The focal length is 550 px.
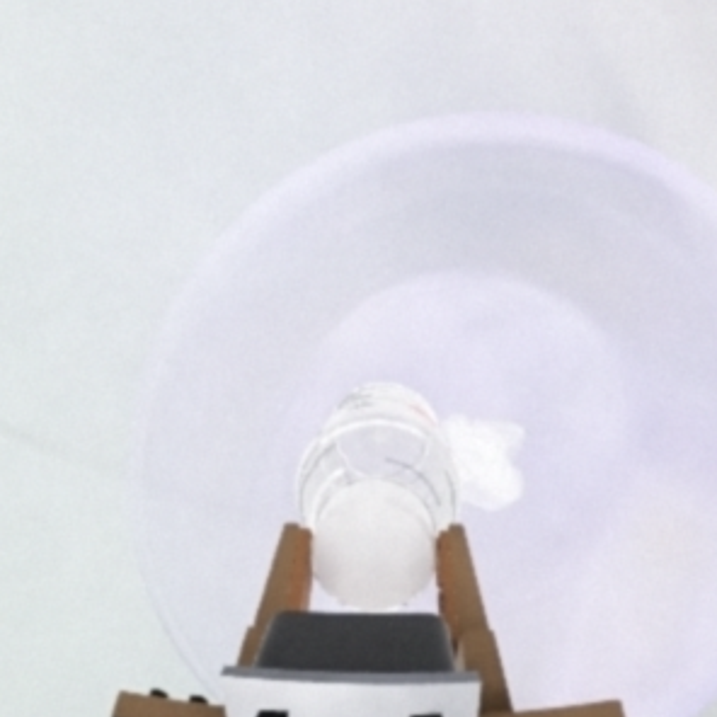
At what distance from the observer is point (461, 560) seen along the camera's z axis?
125 millimetres

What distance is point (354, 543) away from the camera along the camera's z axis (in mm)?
134

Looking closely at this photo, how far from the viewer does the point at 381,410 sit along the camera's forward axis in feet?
0.630

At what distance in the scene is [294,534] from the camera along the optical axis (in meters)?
0.135

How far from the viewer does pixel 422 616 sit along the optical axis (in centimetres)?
6.5

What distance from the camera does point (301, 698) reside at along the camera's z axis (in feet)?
0.162

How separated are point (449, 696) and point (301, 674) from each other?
0.051ft

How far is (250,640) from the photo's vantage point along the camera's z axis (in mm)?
102

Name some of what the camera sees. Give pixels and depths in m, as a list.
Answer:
- crumpled film ball (490, 480): 0.284 m

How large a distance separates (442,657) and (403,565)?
0.262 ft

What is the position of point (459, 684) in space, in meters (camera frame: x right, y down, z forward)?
(0.010, 0.033, 0.048)

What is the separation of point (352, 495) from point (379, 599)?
2.9 centimetres

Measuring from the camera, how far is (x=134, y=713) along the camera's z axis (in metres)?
0.078

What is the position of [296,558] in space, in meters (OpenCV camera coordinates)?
(-0.015, 0.049, 0.128)

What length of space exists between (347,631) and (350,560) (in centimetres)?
7.5
